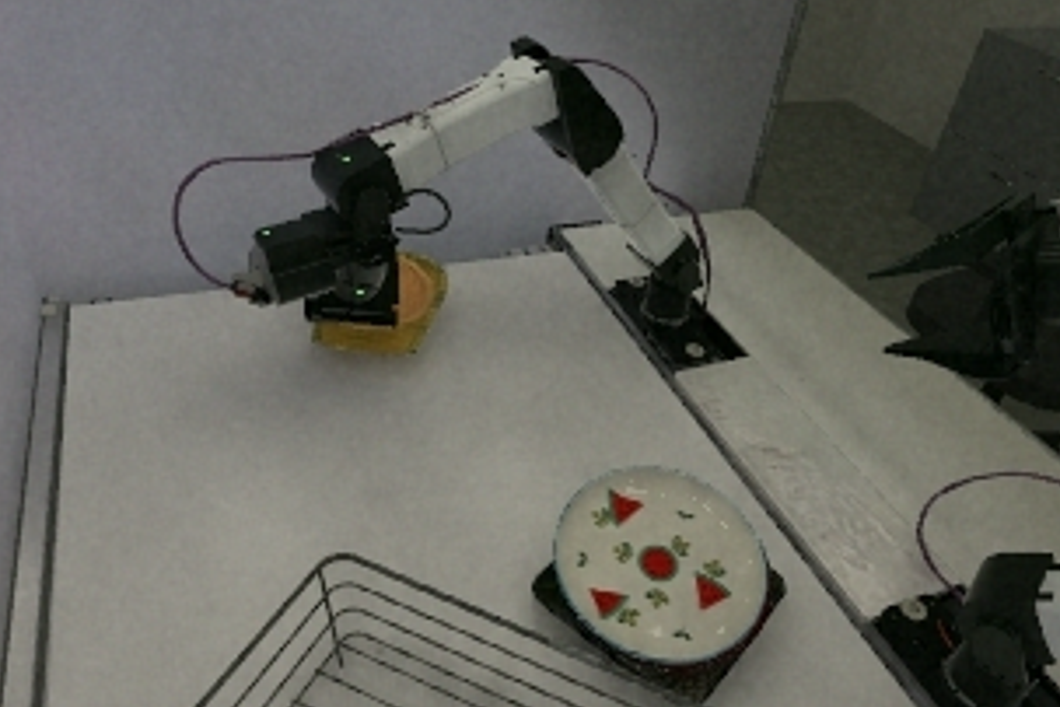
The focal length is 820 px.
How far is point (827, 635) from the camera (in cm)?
80.2
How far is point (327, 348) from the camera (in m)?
1.058
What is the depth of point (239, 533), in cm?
81.5
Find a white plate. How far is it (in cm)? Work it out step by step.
Pixel: (683, 572)
Endpoints: (582, 486), (737, 642)
Size in the image = √((737 - 582)² + (642 - 486)²) = 220 px
Actual size ≈ 20.2 cm
Depth = focal length × actual size / size in the image = 820 × 20.2 / 220 = 75.3 cm
